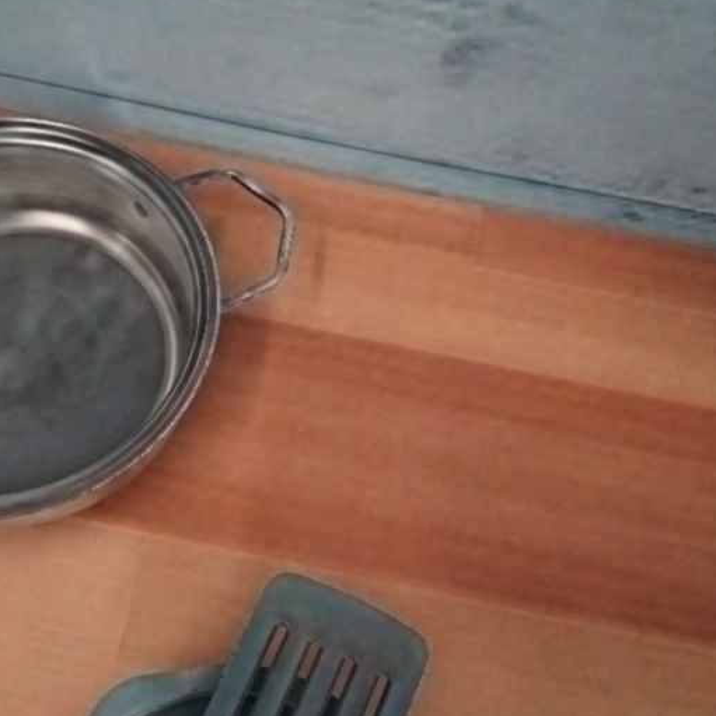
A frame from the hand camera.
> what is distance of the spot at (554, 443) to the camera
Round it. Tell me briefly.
I'd say 23 cm.
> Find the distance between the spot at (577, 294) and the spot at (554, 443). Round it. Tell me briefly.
Just about 4 cm.
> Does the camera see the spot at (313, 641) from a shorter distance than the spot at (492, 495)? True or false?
true
